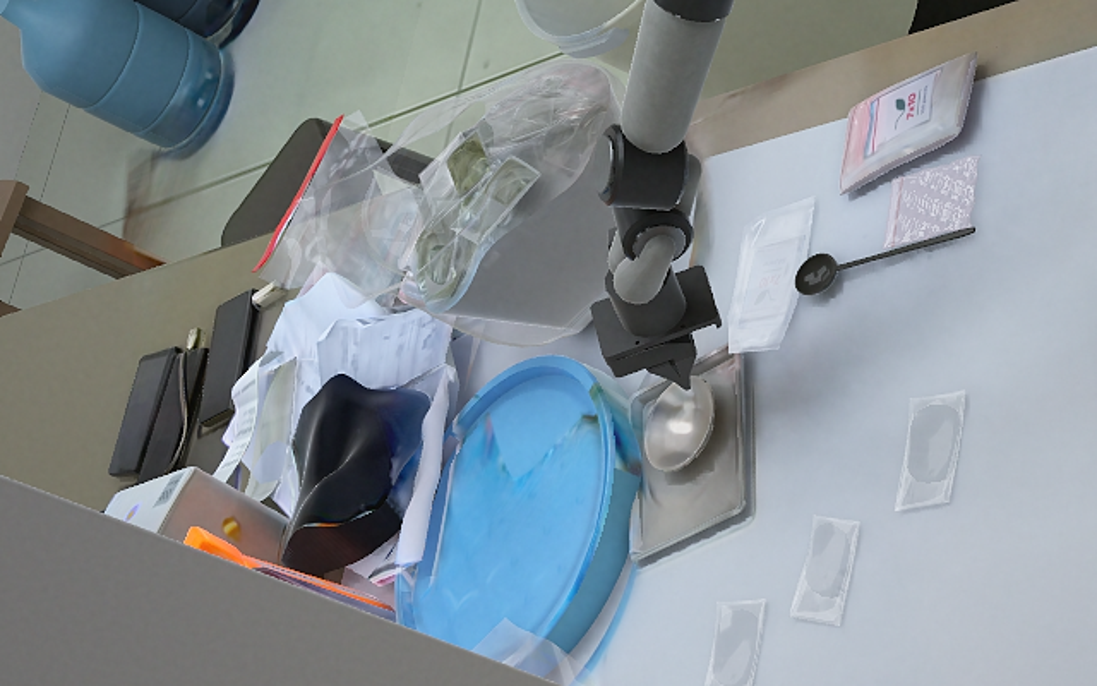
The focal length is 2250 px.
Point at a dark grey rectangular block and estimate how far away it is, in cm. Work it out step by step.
Location: (228, 324)
Edges: (218, 423), (241, 293)
Size in pixels = √((241 − 218)² + (423 − 293)²) = 132 px
Physical size ≈ 16.5 cm
Distance from the camera = focal length × physical size ÷ size in pixels = 2250 × 16.5 ÷ 132 = 281.2 cm
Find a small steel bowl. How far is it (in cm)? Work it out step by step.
Location: (672, 433)
Edges: (657, 469), (703, 379)
Size in pixels = √((703 − 657)² + (469 − 379)²) = 101 px
Physical size ≈ 8.9 cm
Distance from the camera = focal length × physical size ÷ size in pixels = 2250 × 8.9 ÷ 101 = 198.3 cm
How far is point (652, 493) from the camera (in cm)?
201.5
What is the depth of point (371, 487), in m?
2.253
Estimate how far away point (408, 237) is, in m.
2.232
